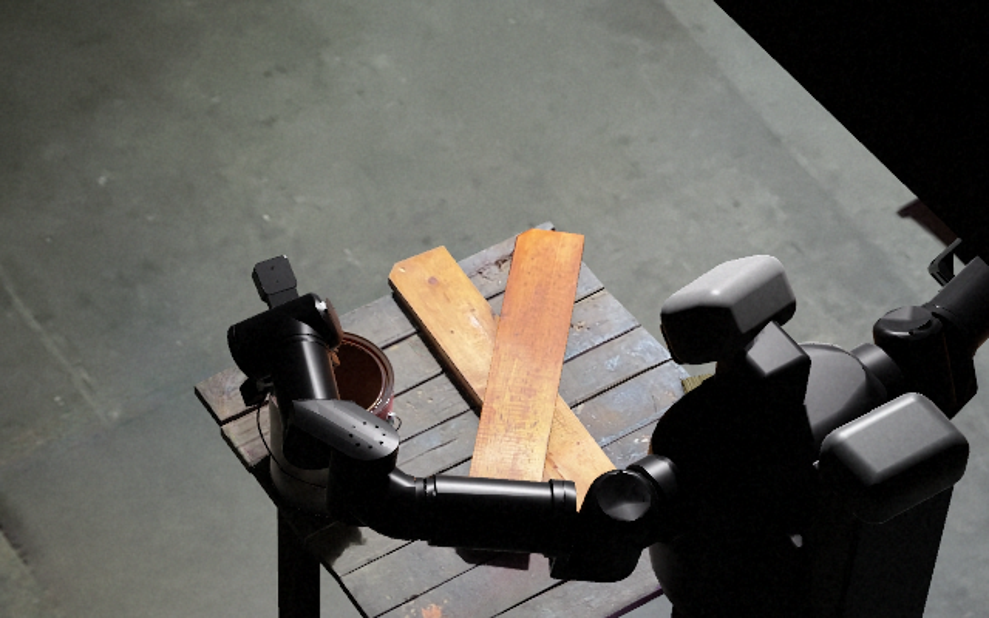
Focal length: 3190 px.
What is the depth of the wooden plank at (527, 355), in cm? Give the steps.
Real size: about 10.2 cm
Edge pixels: (493, 349), (563, 362)
Apparent size = sqrt((563 - 493)^2 + (362 - 349)^2) = 71 px
Depth = focal length * real size / apparent size = 3190 * 10.2 / 71 = 458.3 cm
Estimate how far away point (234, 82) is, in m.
6.058
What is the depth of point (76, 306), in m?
5.662
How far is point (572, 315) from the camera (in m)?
4.607
